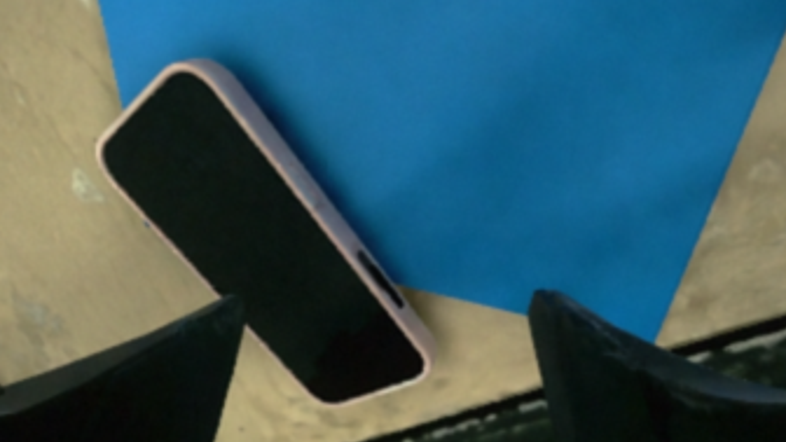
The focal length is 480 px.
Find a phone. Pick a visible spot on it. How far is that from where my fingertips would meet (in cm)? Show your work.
Where the fingertips would meet: at (396, 283), depth ≈ 14.6 cm
Phone: at (216, 174), depth ≈ 17.7 cm
Forward = object depth - fingertip depth = 17.7 - 14.6 = 3.1 cm
Right of the fingertips ≈ -7.2 cm
Down from the fingertips ≈ -3.9 cm
Distance = √(forward² + right² + down²) = √(3.1² + (-7.2)² + (-3.9)²) = 8.8 cm
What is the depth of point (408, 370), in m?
0.205
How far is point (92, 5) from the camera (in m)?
0.177
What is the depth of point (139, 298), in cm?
24.6
